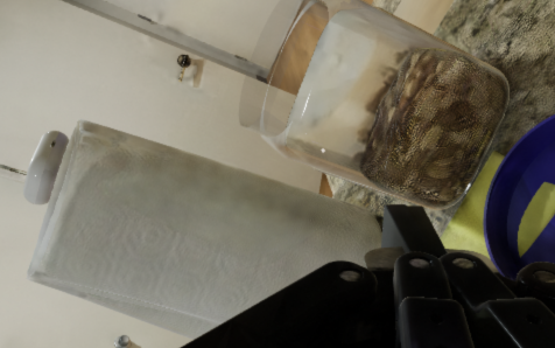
the point at 412,317 vs the clear container seen at 310,53 closest: the point at 412,317
the point at 541,90 vs the point at 350,228 closest: the point at 541,90
the point at 163,160 vs the point at 416,7 closest: the point at 163,160
the point at 524,270 vs the point at 510,228 closest: the point at 524,270
Distance (the point at 350,228, the point at 541,90): 18.8 centimeters
